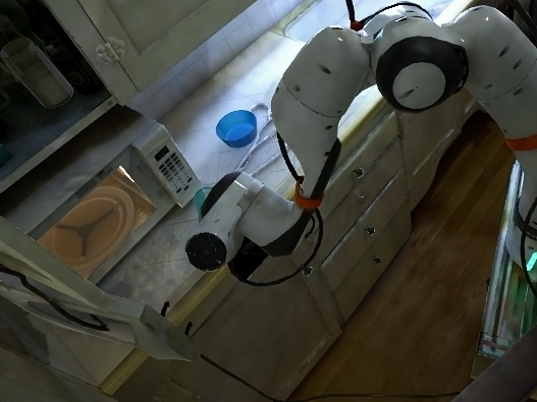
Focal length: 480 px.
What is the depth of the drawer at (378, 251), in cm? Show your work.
True size ≈ 46.1 cm
Edges: (337, 307), (407, 214)
Apparent size = √((407 - 337)² + (307 - 214)²) = 116 px
Depth = focal length × true size / apparent size = 480 × 46.1 / 116 = 190.8 cm
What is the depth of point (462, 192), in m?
2.174
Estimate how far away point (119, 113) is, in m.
1.150
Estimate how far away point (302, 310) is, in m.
1.540
